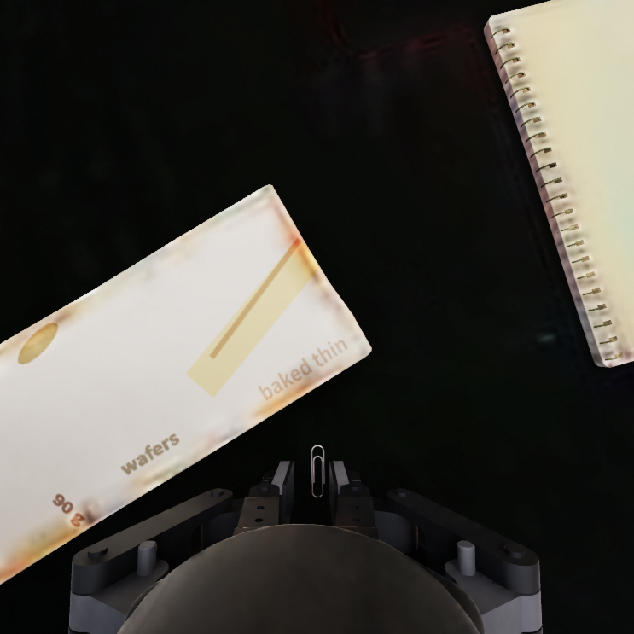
Between the spot at (349, 503) and the spot at (125, 581), the one lying at greater depth is the spot at (349, 503).
The estimated distance from the spot at (130, 330) to the spot at (349, 503) is 11.4 cm.
The depth of the spot at (523, 42) is 21.5 cm.
From where the picture was taken, the spot at (264, 493) is about 14.9 cm away.
From the lens, the spot at (530, 27) is about 21.5 cm away.
The spot at (130, 330) lies at roughly 16.3 cm from the camera.
